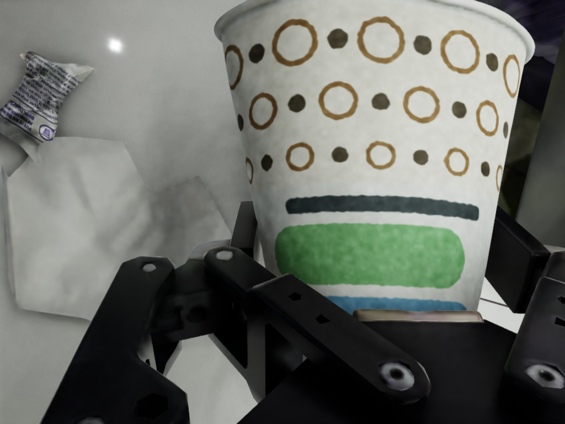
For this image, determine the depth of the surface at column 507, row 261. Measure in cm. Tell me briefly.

The surface at column 507, row 261 sits about 13.6 cm away.

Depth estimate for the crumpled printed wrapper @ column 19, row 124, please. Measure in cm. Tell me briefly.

That's 21.8 cm.

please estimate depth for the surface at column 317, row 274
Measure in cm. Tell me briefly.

About 12.1 cm from the camera.

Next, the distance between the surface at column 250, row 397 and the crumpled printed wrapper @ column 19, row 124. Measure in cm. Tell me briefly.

Around 18.5 cm.

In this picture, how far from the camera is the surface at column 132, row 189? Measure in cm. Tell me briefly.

I'd estimate 22.7 cm.

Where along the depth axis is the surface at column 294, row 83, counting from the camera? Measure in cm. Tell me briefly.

I'd estimate 12.6 cm.

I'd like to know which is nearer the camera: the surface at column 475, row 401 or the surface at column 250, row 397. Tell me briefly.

I'd say the surface at column 475, row 401.

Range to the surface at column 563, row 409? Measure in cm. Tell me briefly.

I'd say 6.8 cm.

